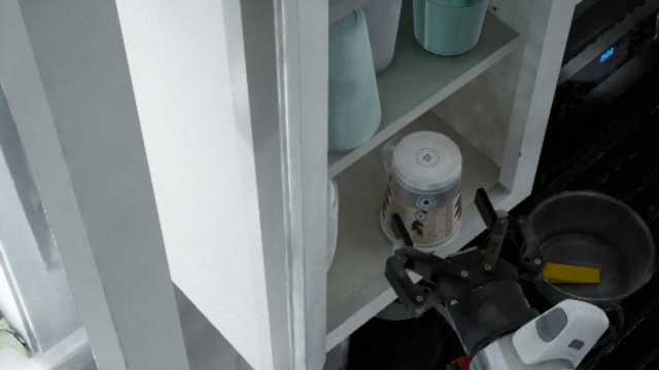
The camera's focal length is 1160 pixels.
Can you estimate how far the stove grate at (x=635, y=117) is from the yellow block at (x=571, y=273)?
13.8 inches
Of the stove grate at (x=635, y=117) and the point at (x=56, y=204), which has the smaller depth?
The point at (x=56, y=204)
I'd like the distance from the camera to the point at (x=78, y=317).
56.8 inches
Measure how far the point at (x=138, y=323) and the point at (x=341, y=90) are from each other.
18.9 inches
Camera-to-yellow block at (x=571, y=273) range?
70.1 inches
